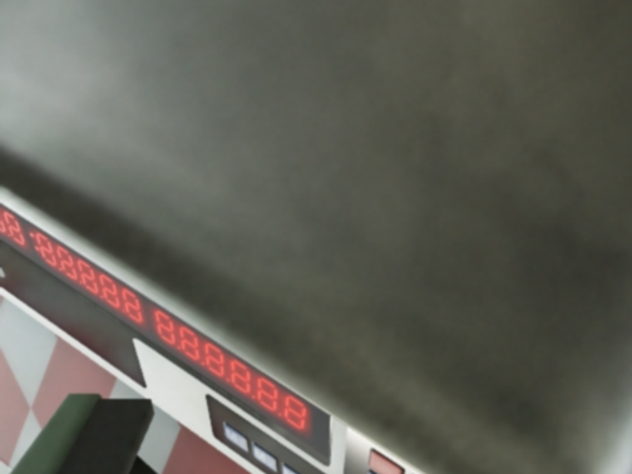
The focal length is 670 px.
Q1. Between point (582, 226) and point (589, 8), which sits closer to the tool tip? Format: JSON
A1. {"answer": "point (582, 226)"}

